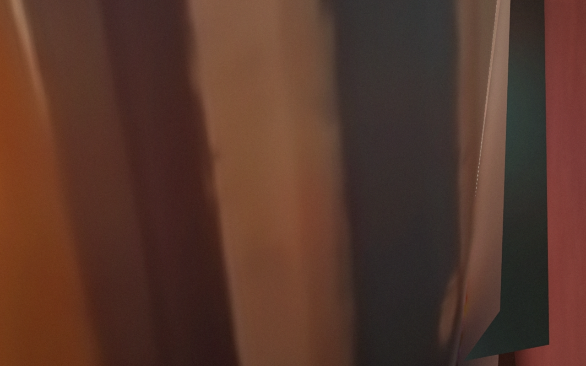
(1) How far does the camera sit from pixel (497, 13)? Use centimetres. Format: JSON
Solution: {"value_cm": 45.8}
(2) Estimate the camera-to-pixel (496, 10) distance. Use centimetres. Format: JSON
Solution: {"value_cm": 46.3}
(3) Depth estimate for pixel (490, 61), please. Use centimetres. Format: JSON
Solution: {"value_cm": 47.2}
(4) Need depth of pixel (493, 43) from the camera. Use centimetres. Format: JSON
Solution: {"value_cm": 46.6}
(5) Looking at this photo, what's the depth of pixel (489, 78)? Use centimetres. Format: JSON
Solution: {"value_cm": 47.3}
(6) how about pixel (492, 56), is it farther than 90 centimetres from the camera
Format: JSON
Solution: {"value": false}
